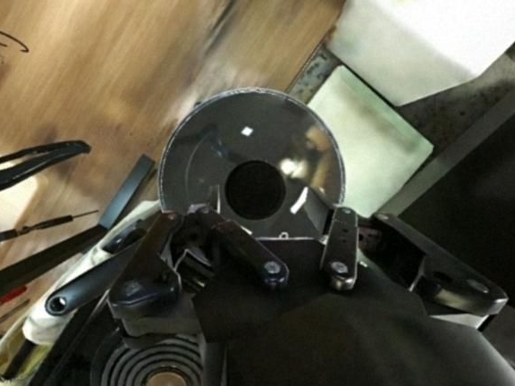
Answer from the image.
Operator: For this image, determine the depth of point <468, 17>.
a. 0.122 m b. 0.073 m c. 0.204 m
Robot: c. 0.204 m
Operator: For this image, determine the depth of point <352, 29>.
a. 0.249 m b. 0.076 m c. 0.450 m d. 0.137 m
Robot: a. 0.249 m
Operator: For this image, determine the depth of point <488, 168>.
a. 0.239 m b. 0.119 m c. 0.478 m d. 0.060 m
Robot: a. 0.239 m
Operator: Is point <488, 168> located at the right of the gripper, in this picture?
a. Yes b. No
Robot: a. Yes
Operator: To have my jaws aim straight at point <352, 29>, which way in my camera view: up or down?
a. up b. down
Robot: a. up
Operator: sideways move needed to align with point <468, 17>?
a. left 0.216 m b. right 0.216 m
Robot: b. right 0.216 m
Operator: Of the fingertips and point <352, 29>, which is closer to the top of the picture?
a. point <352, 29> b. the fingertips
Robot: a. point <352, 29>
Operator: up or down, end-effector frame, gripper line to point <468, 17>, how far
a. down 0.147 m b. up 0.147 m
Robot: b. up 0.147 m
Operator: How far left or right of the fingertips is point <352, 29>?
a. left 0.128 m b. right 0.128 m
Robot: b. right 0.128 m
